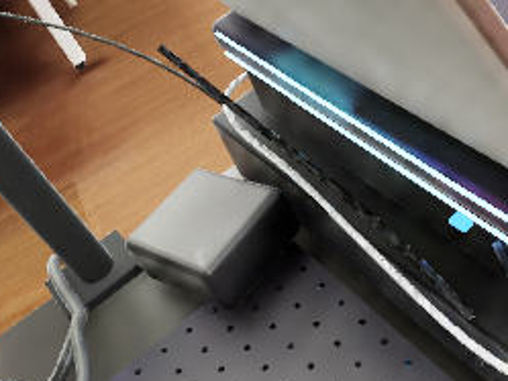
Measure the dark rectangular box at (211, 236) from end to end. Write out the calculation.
Actual span ≈ 11.1 cm
Edge pixels: (171, 285), (256, 183)
Span in the image = √((256 - 171)² + (285 - 183)²) = 133 px
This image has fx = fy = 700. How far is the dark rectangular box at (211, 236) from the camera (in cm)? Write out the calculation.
Depth = focal length × actual span / span in the image = 700 × 11.1 / 133 = 58.4 cm
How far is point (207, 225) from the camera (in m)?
0.564
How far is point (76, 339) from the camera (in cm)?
54.4
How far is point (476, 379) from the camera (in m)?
0.483
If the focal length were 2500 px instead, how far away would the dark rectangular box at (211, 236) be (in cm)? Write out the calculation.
Depth = focal length × actual span / span in the image = 2500 × 11.1 / 133 = 208.6 cm
